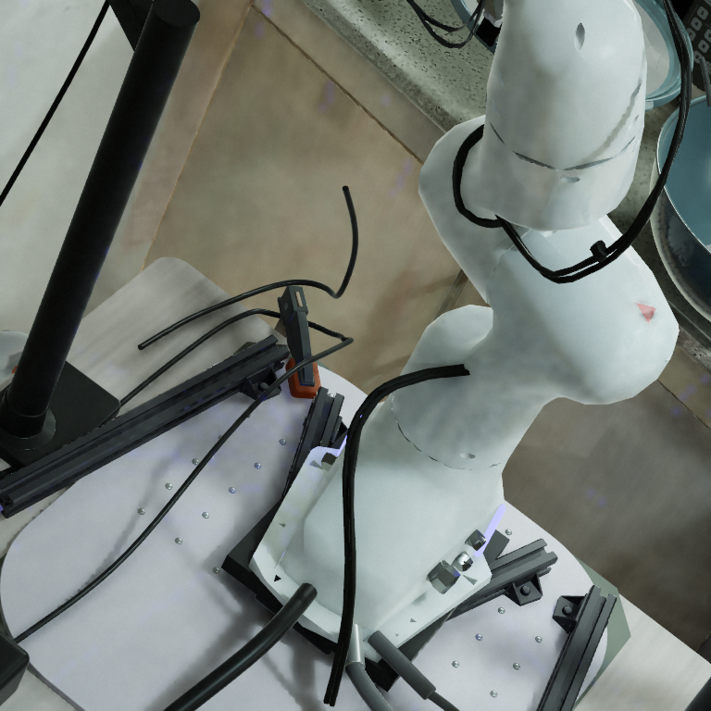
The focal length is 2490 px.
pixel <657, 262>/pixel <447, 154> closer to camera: pixel <447, 154>
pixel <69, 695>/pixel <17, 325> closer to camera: pixel <69, 695>
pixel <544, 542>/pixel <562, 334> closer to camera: pixel <562, 334>
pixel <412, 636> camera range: 2.04 m
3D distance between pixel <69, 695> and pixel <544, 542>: 0.47 m
